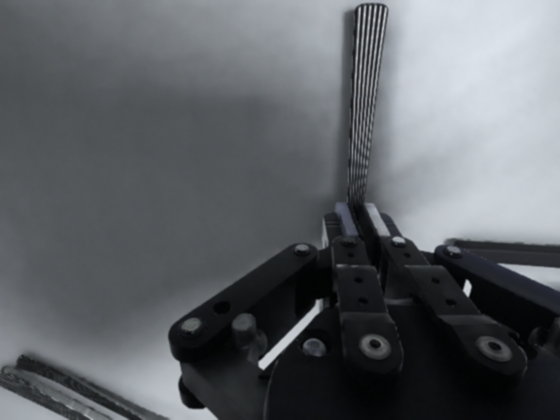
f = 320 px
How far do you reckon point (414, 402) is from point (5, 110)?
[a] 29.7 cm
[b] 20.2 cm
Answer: [b]
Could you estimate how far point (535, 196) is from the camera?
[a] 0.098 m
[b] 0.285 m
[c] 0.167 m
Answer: [c]
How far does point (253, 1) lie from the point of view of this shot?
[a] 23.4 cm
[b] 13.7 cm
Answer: [b]
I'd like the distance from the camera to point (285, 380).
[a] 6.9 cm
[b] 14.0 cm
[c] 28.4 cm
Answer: [a]
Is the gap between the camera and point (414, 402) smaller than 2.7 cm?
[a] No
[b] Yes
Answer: [a]
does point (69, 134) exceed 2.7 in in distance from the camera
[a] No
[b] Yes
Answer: [b]
